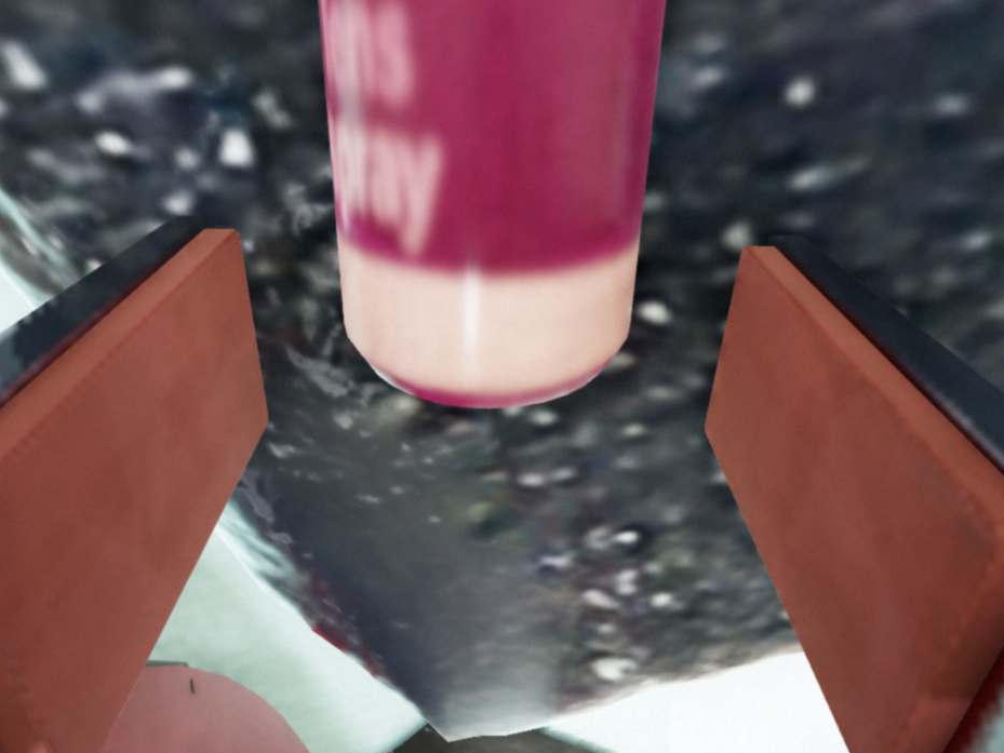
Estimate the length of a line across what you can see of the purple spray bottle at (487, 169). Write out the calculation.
Real span ≈ 2.8 cm
Endpoints: (331, 169), (647, 169)
Span in the image = 647 - 331 = 316 px
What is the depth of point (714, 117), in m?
0.081
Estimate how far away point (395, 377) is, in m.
0.065
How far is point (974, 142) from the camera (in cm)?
8.3
